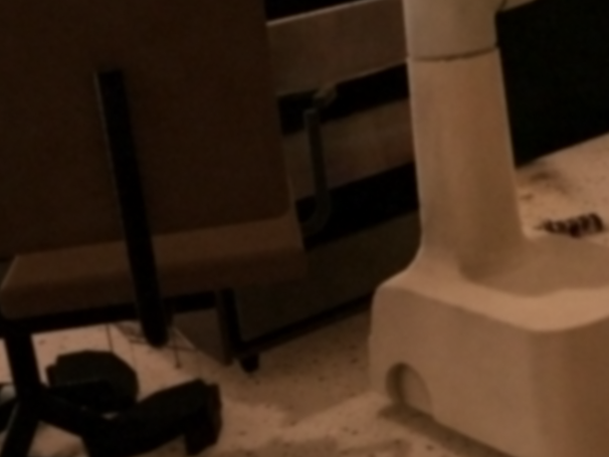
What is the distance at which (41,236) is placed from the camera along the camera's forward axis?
164.5 cm

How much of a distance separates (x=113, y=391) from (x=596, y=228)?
134.8cm

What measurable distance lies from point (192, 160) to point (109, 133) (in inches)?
4.62

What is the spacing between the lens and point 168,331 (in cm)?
169.3

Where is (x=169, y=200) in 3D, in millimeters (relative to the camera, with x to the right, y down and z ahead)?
(-181, -38, 1642)

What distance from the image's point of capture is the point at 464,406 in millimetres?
2074

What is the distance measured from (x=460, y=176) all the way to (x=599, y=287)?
0.30m

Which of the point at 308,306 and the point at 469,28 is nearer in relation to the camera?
the point at 469,28

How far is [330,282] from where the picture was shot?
2.53 m

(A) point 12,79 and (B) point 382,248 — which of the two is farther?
(B) point 382,248

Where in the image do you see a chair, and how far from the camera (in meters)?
(106, 141), 1.611 meters

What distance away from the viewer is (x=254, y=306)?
7.988 ft

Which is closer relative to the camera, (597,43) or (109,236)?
(109,236)

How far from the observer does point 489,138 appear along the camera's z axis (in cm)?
209.4

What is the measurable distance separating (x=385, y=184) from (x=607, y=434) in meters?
1.10

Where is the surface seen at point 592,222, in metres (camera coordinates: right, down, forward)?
(0.720, -0.015, 3.068)

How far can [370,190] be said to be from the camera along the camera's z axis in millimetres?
2916

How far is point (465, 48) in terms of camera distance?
6.705 ft
